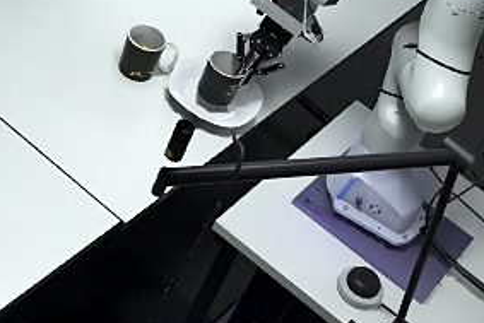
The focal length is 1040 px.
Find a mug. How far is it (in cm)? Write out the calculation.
Pixel: (219, 89)
Endpoints: (211, 103), (232, 51)
Size in the image = √((232 − 211)² + (103 − 51)²) = 56 px
Real size ≈ 12.6 cm
Depth = focal length × real size ÷ size in the image = 1040 × 12.6 ÷ 56 = 234.0 cm
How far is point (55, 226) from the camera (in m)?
1.941
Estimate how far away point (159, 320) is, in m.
2.787
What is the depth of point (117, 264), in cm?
287.9
